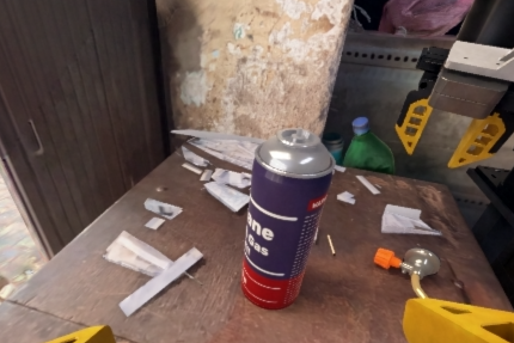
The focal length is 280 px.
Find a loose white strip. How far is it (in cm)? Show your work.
Location: (134, 302)
Edges: (123, 310), (198, 250)
Span in pixels = sqrt((198 - 123)**2 + (310 - 250)**2) = 96 px
Physical span ~ 9.8 cm
Depth = focal length * physical span / span in pixels = 280 * 9.8 / 96 = 28.6 cm
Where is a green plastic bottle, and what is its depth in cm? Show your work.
Location: (363, 157)
Edges: (349, 145), (391, 153)
Span in pixels = sqrt((391 - 349)**2 + (153 - 145)**2) = 43 px
Physical span ~ 8.5 cm
Depth = focal length * physical span / span in pixels = 280 * 8.5 / 43 = 55.3 cm
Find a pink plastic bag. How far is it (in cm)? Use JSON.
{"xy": [424, 16], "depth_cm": 66.2}
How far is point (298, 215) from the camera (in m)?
0.22
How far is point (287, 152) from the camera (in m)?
0.20
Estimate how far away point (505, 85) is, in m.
0.20
